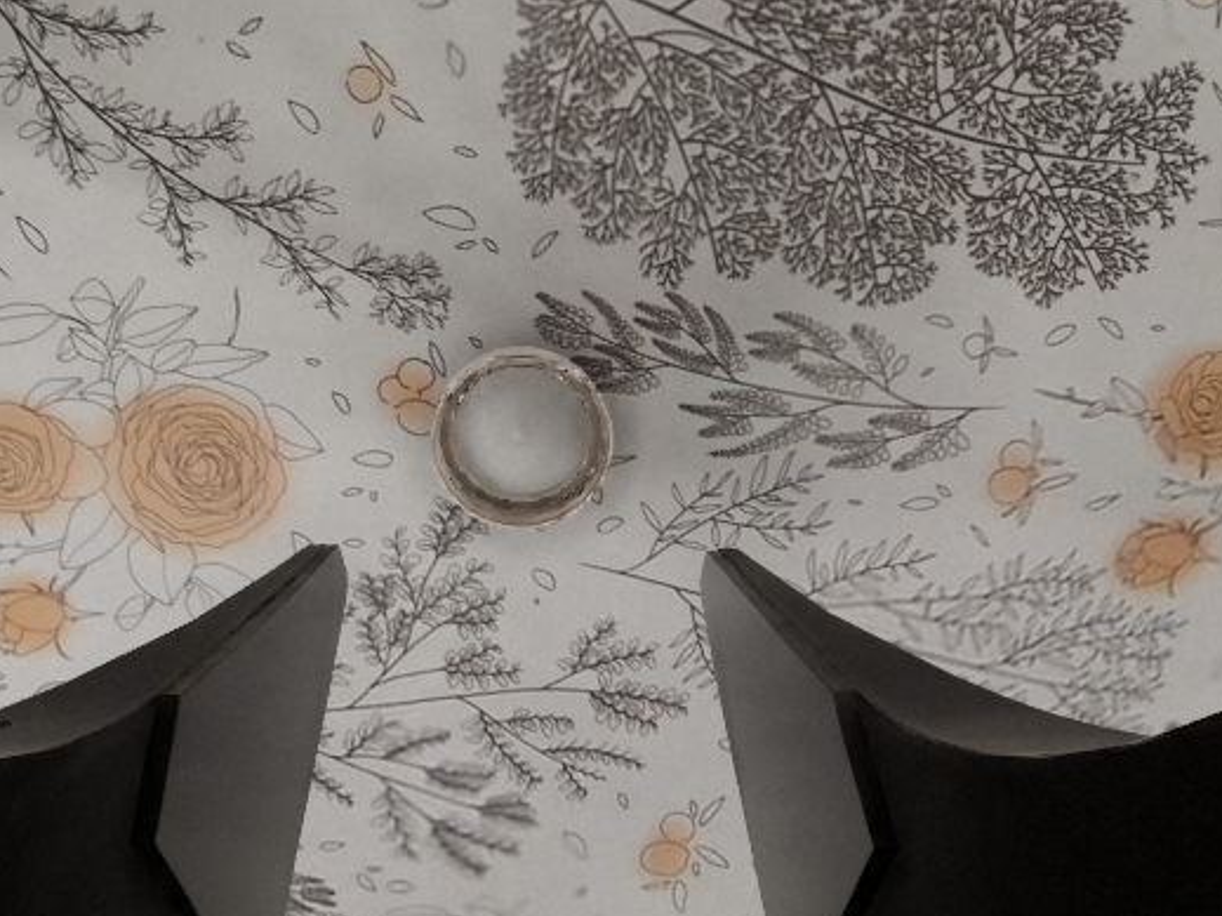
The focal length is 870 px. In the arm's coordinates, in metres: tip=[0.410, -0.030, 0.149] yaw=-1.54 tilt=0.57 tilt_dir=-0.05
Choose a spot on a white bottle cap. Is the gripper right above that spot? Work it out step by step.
White bottle cap: pixel (533, 436)
Where the gripper would land: (519, 440)
Gap right in the image ~ 0.004 m
Gap up in the image ~ 0.001 m
Image right, in the arm's axes = (cos(yaw), sin(yaw)) = (cos(-1.54), sin(-1.54)) = (0.031, -1.000)
Image up, in the arm's axes = (-sin(yaw), cos(yaw)) = (1.000, 0.031)
Move = gap right * image right + gap up * image up = 0.004 * (0.031, -1.000) + 0.001 * (1.000, 0.031) = (0.001, -0.004) m
Goal = tip + move = (0.410, -0.030) + (0.001, -0.004) = (0.411, -0.034) m
Length of the move = sqrt(0.001**2 + (-0.004)**2) = 0.004 m
Lined up (within 0.02 m)? 0.004 < 0.02, so yes
